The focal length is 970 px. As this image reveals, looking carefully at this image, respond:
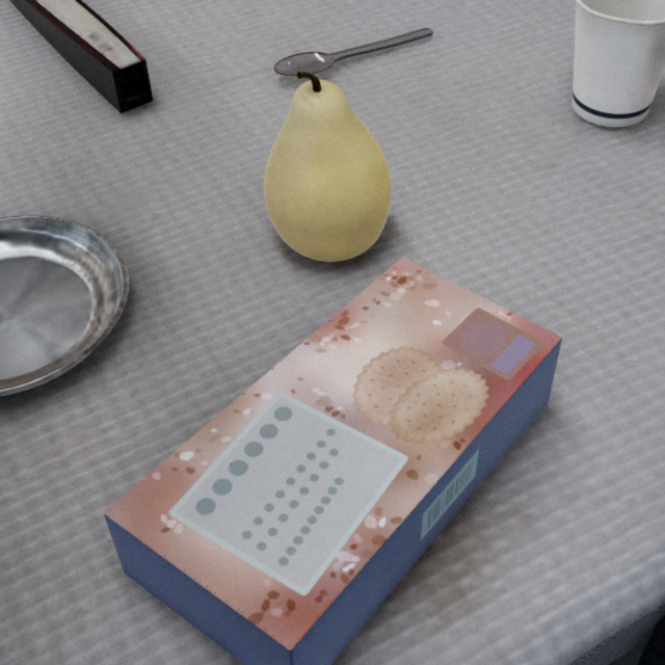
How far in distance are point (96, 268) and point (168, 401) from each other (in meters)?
0.111

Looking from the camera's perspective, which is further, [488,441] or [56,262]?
[56,262]

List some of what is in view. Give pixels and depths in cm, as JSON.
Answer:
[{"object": "clear spoon", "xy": [308, 64], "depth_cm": 71.8}, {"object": "yellow pear", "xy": [334, 207], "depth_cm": 53.2}]

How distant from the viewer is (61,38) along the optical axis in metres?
0.718

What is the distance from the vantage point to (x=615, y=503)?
1.486 ft

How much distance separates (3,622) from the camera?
16.47 inches

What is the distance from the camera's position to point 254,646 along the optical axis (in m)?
0.377

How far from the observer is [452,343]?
0.457 metres

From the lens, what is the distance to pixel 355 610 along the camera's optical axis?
15.47 inches

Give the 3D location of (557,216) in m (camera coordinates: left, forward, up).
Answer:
(-0.138, 0.597, 0.071)

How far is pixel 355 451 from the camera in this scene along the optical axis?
0.415 metres

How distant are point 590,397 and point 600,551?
0.296 feet

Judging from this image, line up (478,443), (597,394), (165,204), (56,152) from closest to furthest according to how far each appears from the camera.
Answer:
1. (478,443)
2. (597,394)
3. (165,204)
4. (56,152)

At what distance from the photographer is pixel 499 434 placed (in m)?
0.446

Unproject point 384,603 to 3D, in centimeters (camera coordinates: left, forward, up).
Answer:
(-2.3, 42.1, -11.7)

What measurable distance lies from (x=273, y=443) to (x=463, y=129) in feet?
1.076

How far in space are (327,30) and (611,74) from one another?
237mm

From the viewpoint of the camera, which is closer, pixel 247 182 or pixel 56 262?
pixel 56 262
